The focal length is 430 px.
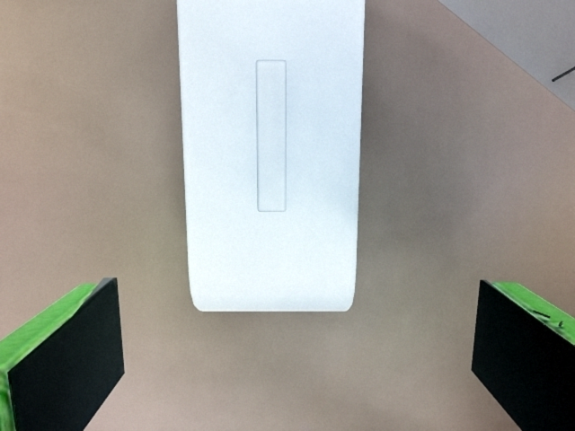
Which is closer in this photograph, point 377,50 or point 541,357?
point 541,357

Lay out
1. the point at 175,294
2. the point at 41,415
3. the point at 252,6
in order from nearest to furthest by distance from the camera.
1. the point at 41,415
2. the point at 252,6
3. the point at 175,294

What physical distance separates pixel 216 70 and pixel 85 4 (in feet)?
0.353

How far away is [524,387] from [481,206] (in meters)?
0.153

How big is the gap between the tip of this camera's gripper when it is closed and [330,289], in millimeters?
43

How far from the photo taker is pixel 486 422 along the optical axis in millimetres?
242

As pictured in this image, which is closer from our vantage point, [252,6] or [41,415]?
[41,415]

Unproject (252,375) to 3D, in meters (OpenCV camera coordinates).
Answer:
(-0.020, 0.089, 0.236)

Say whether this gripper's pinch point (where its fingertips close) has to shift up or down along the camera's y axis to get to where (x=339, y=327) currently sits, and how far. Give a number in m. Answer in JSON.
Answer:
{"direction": "down", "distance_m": 0.037}

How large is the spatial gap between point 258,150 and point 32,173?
0.455 feet

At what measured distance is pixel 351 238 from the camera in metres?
0.149

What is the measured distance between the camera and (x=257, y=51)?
5.41 inches

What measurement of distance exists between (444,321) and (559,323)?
0.543 feet

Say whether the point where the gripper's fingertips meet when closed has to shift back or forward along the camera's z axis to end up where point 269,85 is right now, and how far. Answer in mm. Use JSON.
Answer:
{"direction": "forward", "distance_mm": 26}

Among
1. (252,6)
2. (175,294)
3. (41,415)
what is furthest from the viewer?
(175,294)

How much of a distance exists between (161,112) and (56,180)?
64 millimetres

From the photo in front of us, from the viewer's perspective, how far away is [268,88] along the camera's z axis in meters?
0.139

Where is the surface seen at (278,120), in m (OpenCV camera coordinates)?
(-0.003, -0.031, 0.140)

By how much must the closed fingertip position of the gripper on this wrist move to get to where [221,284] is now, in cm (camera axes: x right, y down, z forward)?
(-2.6, 0.1, 4.0)

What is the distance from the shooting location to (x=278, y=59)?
5.43 inches

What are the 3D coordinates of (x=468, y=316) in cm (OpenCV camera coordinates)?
(9.7, 5.4, 23.0)

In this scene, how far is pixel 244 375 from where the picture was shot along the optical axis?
236mm

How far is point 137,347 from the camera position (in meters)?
0.233

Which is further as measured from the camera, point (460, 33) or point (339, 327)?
point (339, 327)

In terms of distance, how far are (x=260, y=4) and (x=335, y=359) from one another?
180 millimetres

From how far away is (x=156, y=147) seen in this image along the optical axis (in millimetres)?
213

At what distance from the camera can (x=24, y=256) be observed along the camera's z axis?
8.77 inches
